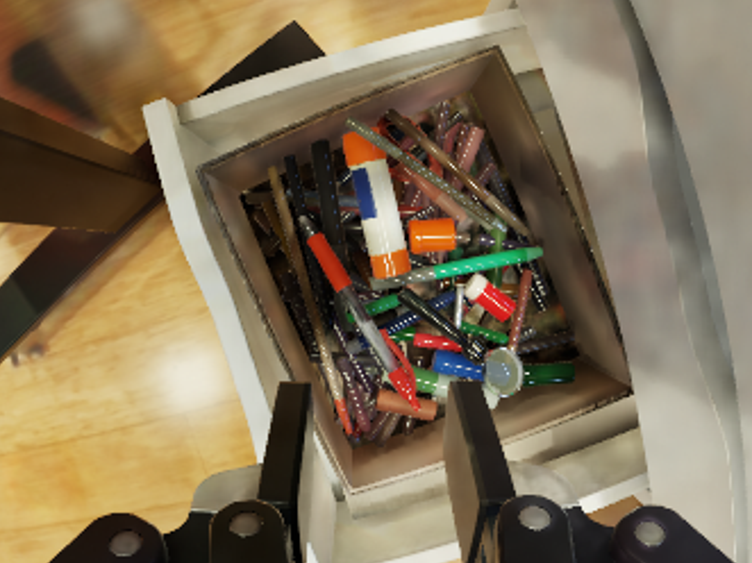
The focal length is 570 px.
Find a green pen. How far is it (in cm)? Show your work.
Position in the image: (439, 273)
Endpoints: (370, 285), (542, 250)
Size in pixels = √((542 − 370)² + (285 − 250)²) = 176 px
Actual size ≈ 11.8 cm
Distance = focal length × actual size / size in pixels = 570 × 11.8 / 176 = 38.2 cm
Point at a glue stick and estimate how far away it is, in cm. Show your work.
Position in the image: (371, 196)
Endpoints: (360, 136), (394, 276)
Size in pixels = √((394 − 360)² + (276 − 136)²) = 144 px
Actual size ≈ 8.9 cm
Distance = focal length × actual size / size in pixels = 570 × 8.9 / 144 = 35.2 cm
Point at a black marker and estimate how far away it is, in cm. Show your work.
Position in the image: (323, 153)
Endpoints: (319, 141), (337, 258)
Size in pixels = √((337 − 319)² + (258 − 141)²) = 118 px
Actual size ≈ 7.7 cm
Distance = focal length × actual size / size in pixels = 570 × 7.7 / 118 = 37.2 cm
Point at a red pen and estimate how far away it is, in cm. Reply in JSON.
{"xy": [314, 237], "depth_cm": 36.0}
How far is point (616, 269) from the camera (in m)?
0.28
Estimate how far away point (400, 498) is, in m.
0.40
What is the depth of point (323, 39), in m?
0.77
